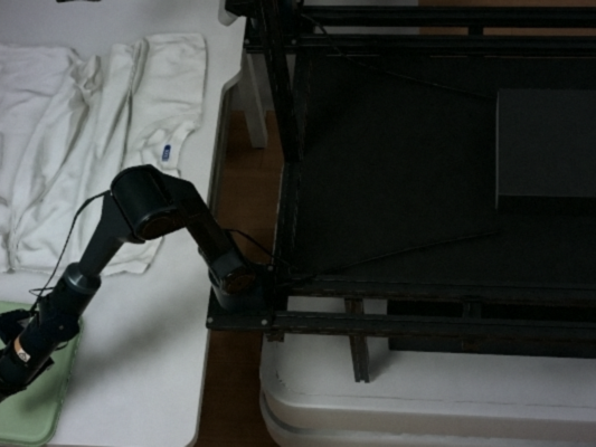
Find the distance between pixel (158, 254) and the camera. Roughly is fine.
~2.1m.
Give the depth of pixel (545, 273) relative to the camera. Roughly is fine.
~2.0m.
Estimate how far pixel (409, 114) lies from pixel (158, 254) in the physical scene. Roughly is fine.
~0.5m.
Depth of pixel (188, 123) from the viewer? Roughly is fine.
~2.2m.
